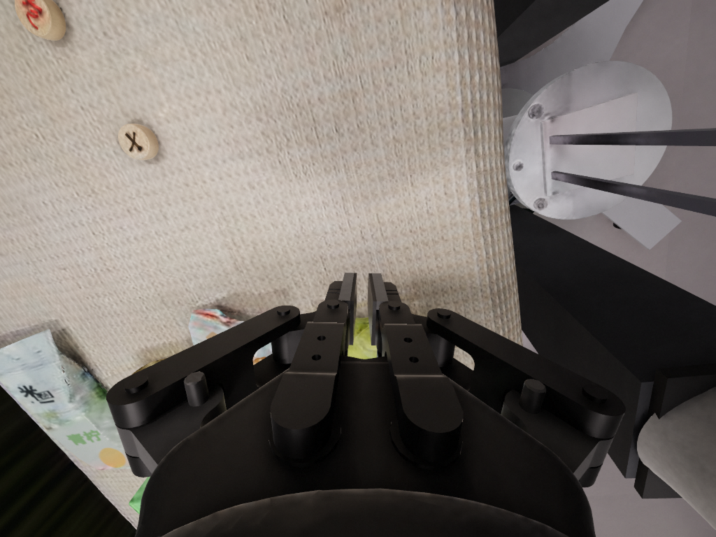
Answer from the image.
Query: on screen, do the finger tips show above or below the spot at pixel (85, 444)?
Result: Above
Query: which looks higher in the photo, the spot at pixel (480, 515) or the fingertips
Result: The fingertips
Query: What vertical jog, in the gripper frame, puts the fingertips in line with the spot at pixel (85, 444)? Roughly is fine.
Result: 26 centimeters down
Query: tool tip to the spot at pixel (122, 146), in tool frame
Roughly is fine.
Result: 18 centimeters to the left, 8 centimeters up, 9 centimeters forward
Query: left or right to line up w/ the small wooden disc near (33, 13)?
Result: Left
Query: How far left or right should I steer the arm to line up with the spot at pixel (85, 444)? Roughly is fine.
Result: 34 centimeters to the left
